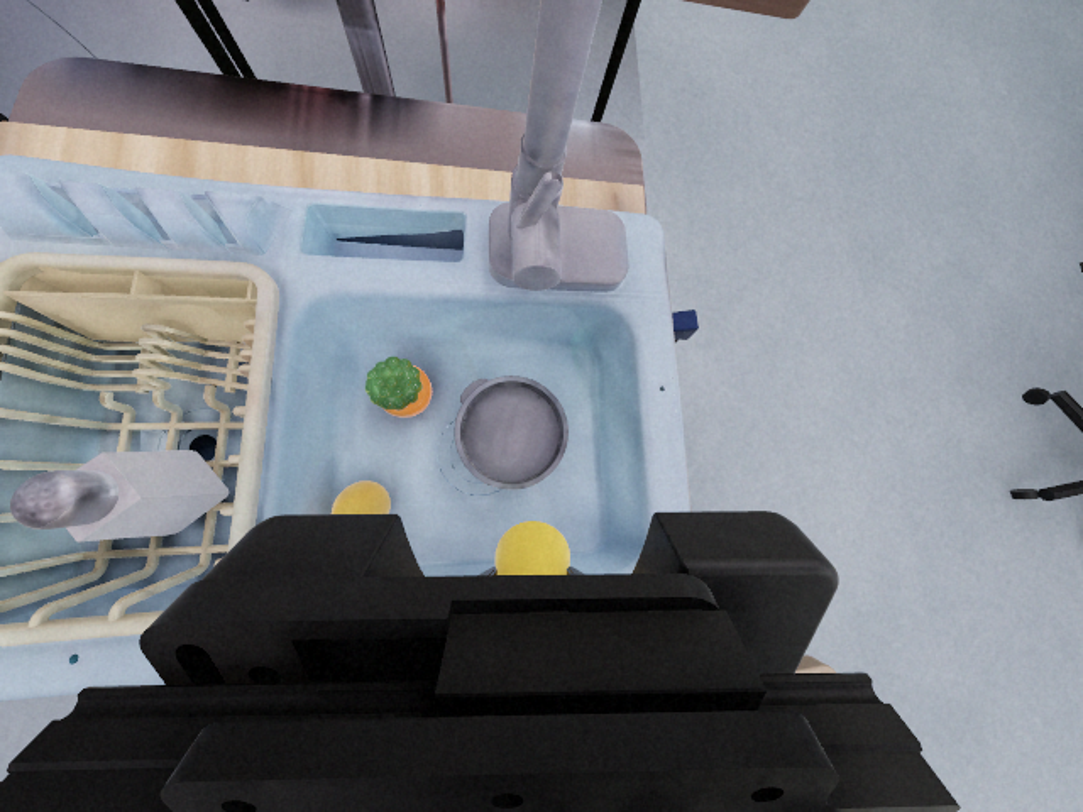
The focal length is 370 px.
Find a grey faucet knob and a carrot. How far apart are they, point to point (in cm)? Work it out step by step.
Grey faucet knob: at (542, 263), depth ~ 17.7 cm
Carrot: at (395, 379), depth ~ 22.2 cm
Gap in the image plane ~ 10.4 cm
Depth gap = 22.2 - 17.7 = 4.5 cm
Distance = sqrt(gap in the image plane**2 + depth gap**2) = sqrt(10.4**2 + 4.5**2) = 11.3 cm
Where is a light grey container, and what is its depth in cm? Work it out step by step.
Pixel: (131, 479)
Edge pixels: (115, 452), (122, 537)
Span in pixels = sqrt((122 - 115)**2 + (537 - 452)**2) = 85 px
Actual span ~ 4.3 cm
Depth = focal length * actual span / span in pixels = 370 * 4.3 / 85 = 18.7 cm
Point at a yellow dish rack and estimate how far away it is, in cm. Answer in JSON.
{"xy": [161, 320], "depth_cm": 20.7}
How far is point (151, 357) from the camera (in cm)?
19.6
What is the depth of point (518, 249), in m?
0.182
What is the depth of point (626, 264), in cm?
23.3
